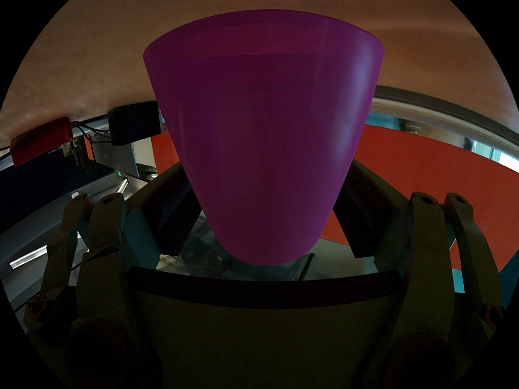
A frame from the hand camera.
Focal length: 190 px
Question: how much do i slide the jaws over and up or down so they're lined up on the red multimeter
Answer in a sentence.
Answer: Move the gripper 363 mm to the left and 57 mm up.

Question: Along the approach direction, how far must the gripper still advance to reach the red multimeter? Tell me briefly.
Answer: About 96 mm along the axis.

